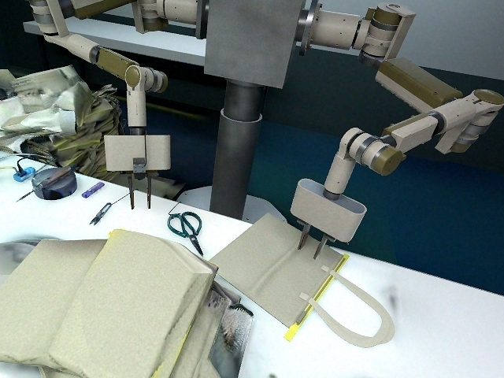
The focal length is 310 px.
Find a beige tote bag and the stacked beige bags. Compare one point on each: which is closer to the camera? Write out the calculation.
Beige tote bag: at (290, 269), depth ~ 80.0 cm
Stacked beige bags: at (153, 282), depth ~ 53.7 cm
Comparison: 53.7 < 80.0
Closer: stacked beige bags
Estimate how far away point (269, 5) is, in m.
0.89
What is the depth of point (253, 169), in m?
2.67
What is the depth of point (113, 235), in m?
0.63
